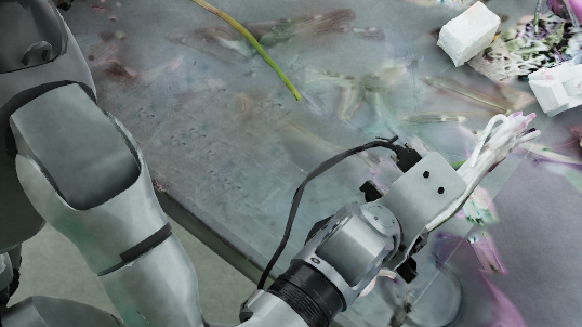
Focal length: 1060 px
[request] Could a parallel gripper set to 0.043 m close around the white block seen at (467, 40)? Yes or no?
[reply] no
